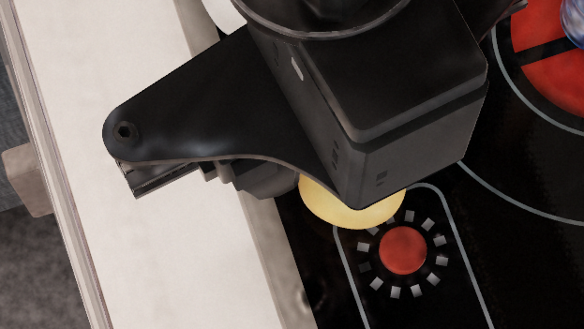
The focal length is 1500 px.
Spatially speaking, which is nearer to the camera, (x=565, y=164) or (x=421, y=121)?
(x=421, y=121)

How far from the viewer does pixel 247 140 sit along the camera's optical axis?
1.001 feet

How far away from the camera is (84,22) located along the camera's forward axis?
0.40 m

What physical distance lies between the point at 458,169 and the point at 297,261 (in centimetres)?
4.7

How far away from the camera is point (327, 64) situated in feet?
0.87

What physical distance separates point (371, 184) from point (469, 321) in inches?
3.54

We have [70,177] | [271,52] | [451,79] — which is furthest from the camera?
[70,177]

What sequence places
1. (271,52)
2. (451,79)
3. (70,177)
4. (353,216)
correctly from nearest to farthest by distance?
(451,79), (271,52), (353,216), (70,177)

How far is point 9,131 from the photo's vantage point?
0.91 meters

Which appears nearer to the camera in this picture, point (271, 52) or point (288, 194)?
point (271, 52)

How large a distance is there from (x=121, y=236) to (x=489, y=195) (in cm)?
9.3

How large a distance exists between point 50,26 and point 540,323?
148 mm

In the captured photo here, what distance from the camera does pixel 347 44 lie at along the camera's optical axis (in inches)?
10.45

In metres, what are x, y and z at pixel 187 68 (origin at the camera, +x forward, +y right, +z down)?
(0.310, -0.022, -0.020)

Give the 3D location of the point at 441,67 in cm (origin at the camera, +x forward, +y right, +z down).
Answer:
(26.4, 2.6, -1.7)

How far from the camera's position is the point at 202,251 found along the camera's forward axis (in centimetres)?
37.7

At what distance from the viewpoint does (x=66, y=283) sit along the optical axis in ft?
3.38

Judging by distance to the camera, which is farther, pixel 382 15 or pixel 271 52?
pixel 271 52

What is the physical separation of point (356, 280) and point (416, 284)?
0.58 inches

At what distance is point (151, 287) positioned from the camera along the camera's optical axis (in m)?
0.37

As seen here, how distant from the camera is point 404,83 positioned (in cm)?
26.4

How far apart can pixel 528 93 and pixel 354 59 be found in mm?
128

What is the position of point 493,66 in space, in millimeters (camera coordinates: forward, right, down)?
(385, 52, -25)
